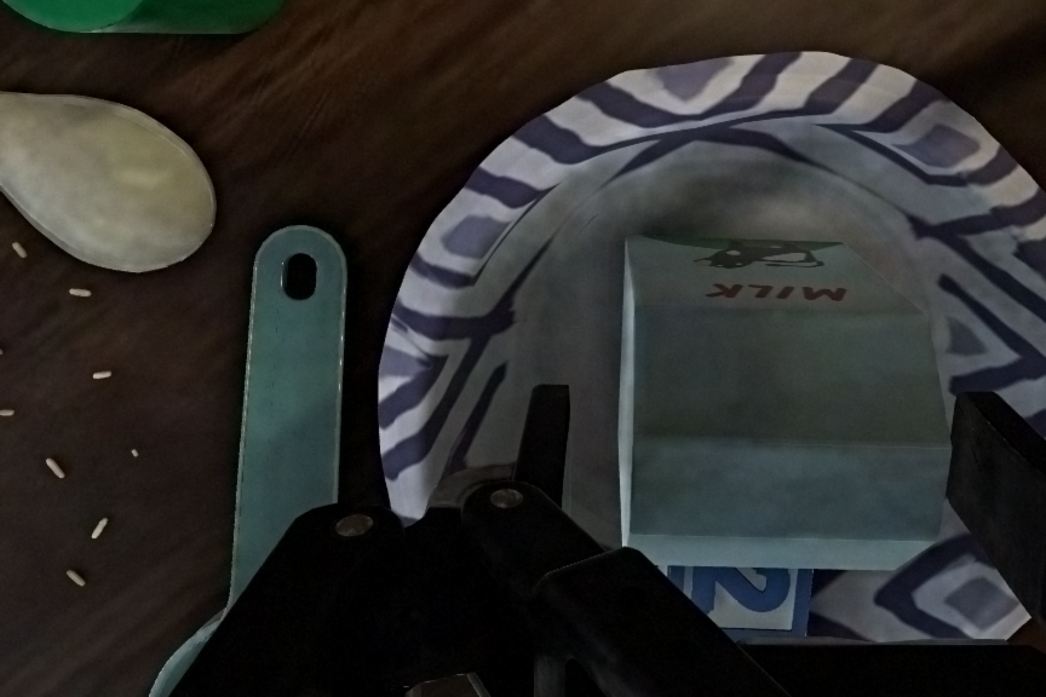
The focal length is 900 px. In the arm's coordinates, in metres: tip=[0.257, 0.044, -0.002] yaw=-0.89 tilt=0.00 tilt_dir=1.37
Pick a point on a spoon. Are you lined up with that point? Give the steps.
Spoon: at (98, 160)
Going straight down, the gripper lands at: (725, 347)
Offset right in the picture: about -0.135 m
Offset up in the picture: about 0.043 m
Picture right, in the arm's axes = (cos(yaw), sin(yaw)) = (cos(-0.89), sin(-0.89)) = (0.629, -0.777)
Picture up, in the arm's axes = (-sin(yaw), cos(yaw)) = (0.777, 0.629)
Move = offset right * picture right + offset up * picture up = -0.135 * (0.629, -0.777) + 0.043 * (0.777, 0.629) = (-0.052, 0.132) m
Goal = tip + move = (0.257, 0.044) + (-0.052, 0.132) = (0.205, 0.176) m
Length of the move = sqrt((-0.052)^2 + 0.132^2) = 0.142 m
Lined up (within 0.02 m)? 0.142 >= 0.02, so no
